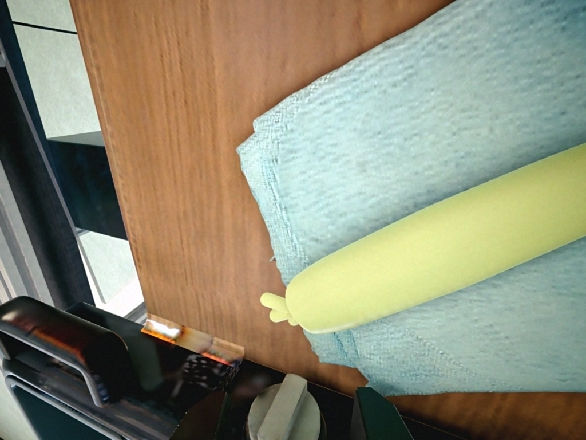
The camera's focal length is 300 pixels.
Measure the spot at (x=220, y=21) to the spoon at (x=541, y=213), straight line.
[a] 7.1 inches [b] 2.0 inches [c] 1.1 inches [d] 3.8 inches
d
What is the depth value of the spoon at (x=541, y=213)?
[a] 3.7 inches [b] 2.3 inches
b
Give me the depth of the spot at (x=430, y=382).
[a] 2.8 inches [b] 3.9 inches
b
The spot at (x=28, y=266) or the spot at (x=440, y=133), farther from camera?
[a] the spot at (x=440, y=133) [b] the spot at (x=28, y=266)
b
What's the distance to the spot at (x=481, y=130) from the camera position?
[a] 2.7 inches [b] 5.3 inches
a
